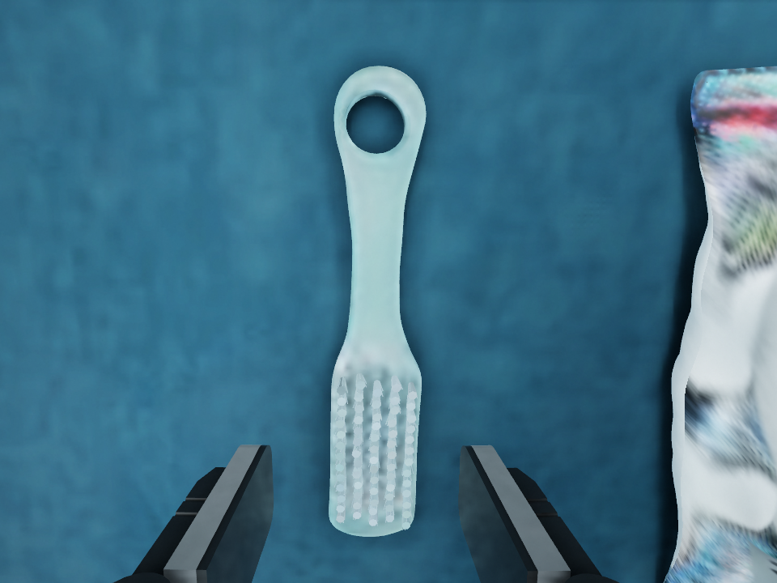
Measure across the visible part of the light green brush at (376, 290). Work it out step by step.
Actual size ≈ 15.4 cm
Endpoints: (373, 536), (380, 66)
Size in pixels = √((380 - 373)² + (536 - 66)²) = 470 px
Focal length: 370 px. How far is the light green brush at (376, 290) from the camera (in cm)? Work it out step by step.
Depth = focal length × actual size / size in pixels = 370 × 15.4 / 470 = 12.1 cm
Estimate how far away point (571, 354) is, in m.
0.13
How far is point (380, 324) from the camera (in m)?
0.13
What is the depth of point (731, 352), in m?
0.11
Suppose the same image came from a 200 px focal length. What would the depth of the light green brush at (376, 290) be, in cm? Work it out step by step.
Depth = focal length × actual size / size in pixels = 200 × 15.4 / 470 = 6.6 cm
